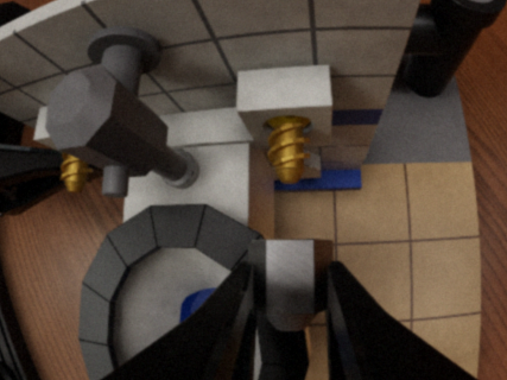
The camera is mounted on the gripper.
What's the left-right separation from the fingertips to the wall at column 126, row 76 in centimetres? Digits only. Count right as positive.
-4.3

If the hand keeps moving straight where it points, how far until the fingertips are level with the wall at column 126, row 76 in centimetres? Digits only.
0.5

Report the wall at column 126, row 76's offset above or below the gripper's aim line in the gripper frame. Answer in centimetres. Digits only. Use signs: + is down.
-6.0

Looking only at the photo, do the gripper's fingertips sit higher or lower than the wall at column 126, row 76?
lower

